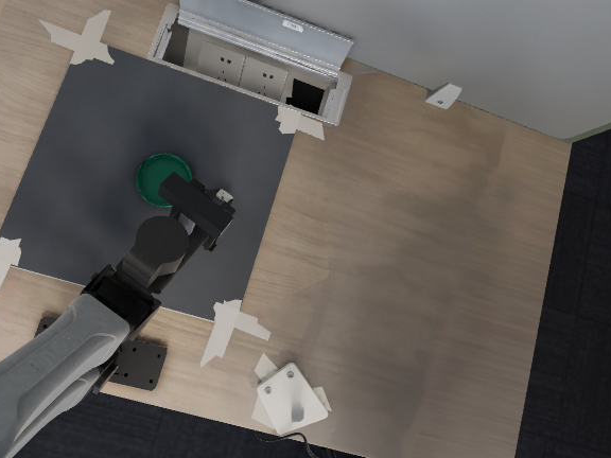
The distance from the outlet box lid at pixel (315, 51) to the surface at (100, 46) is 37.7 cm.
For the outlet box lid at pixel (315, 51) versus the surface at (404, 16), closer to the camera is the surface at (404, 16).
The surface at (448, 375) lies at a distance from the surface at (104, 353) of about 58.5 cm.
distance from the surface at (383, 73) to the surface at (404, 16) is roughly 16.4 cm
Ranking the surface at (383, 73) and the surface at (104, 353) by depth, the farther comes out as the surface at (383, 73).
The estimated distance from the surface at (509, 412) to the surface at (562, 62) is 59.9 cm.
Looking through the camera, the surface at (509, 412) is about 72.8 cm away.
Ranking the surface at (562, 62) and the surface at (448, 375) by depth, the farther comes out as the surface at (448, 375).
